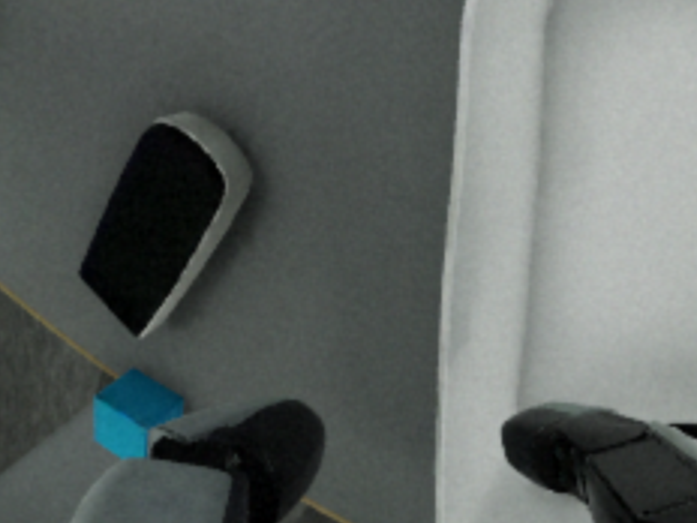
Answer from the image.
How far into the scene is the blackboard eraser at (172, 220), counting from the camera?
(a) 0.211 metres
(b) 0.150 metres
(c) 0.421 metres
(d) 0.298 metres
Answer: (d)
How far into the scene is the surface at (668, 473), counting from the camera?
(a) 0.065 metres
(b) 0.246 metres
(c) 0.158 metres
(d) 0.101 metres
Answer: (d)
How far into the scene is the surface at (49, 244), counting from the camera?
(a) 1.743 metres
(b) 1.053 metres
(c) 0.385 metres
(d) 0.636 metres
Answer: (c)
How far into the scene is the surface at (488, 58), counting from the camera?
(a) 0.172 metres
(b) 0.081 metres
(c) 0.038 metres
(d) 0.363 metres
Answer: (a)
